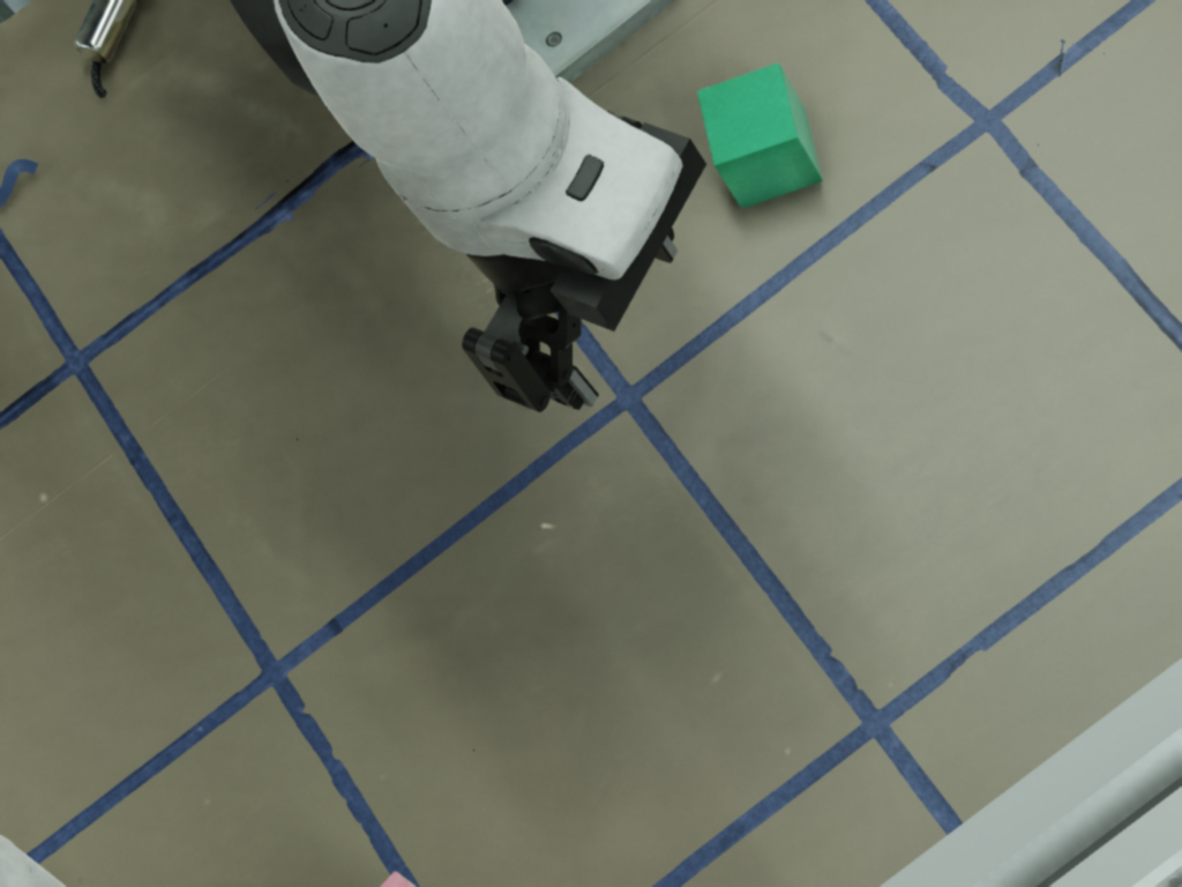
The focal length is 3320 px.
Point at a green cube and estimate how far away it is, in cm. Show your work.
Pixel: (743, 154)
Opposite edges: (738, 76), (779, 196)
Size in the image = sqrt((779 - 738)^2 + (196 - 76)^2) = 127 px
Actual size ≈ 6.9 cm
Depth = focal length * actual size / size in the image = 3320 * 6.9 / 127 = 180.4 cm
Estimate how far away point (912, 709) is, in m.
1.649
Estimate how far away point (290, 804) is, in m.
1.745
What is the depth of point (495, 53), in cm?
140.3
